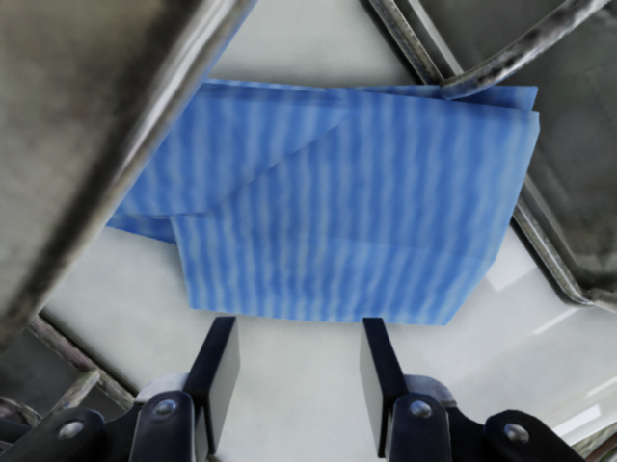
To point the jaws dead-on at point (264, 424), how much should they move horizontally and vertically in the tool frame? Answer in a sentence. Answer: The sideways and vertical offset from the gripper's axis to point (264, 424) is 1.7 cm left and 6.5 cm down.
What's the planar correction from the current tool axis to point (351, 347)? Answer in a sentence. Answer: The offset is 2.2 cm right and 2.2 cm down.
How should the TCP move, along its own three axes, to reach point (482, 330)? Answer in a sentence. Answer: Using the gripper's own axes, the move from the fingertips to point (482, 330) is 7.9 cm right, 1.3 cm down and 2.4 cm forward.
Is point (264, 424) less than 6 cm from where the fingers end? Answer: nope
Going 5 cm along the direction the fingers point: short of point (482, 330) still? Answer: nope
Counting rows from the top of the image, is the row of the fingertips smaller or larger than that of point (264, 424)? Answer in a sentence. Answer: The row number is smaller for the fingertips.
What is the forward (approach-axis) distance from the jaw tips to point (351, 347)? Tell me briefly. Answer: Approx. 2.4 cm.
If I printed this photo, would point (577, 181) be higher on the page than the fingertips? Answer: Yep.
